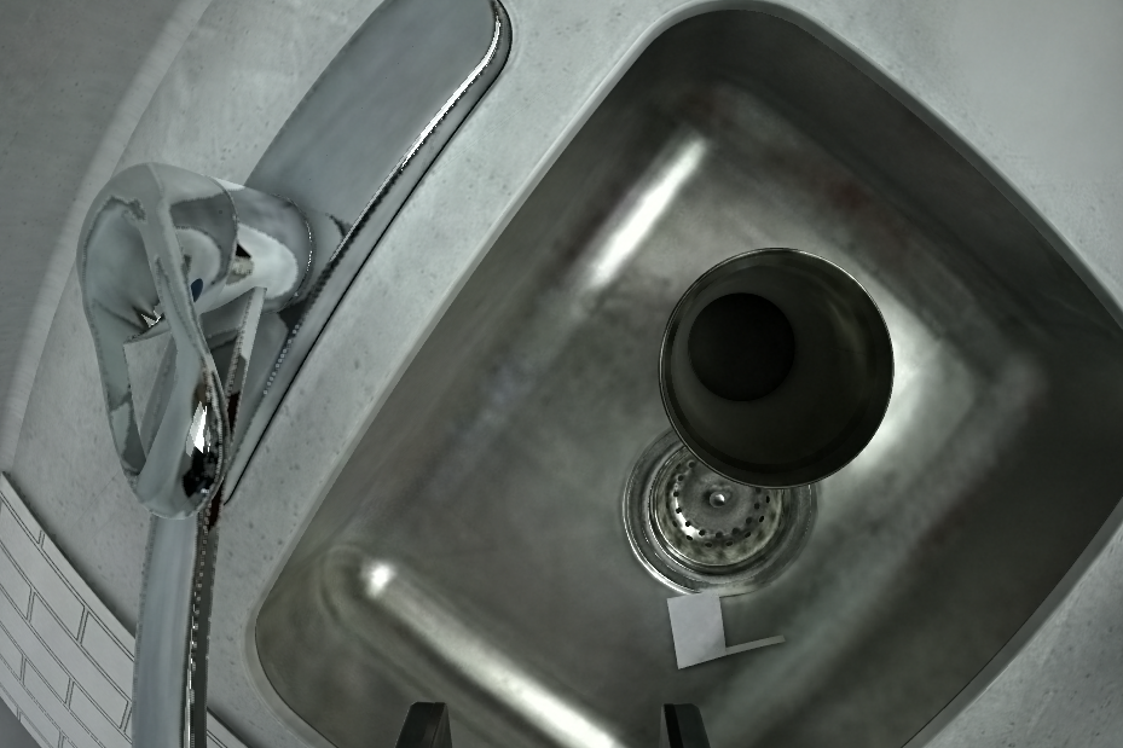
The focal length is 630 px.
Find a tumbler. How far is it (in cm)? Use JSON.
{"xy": [740, 338], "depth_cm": 34.3}
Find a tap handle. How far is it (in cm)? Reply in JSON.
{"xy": [127, 241], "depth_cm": 12.5}
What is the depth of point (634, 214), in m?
0.347
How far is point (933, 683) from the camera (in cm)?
24.6
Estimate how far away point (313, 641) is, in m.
0.334
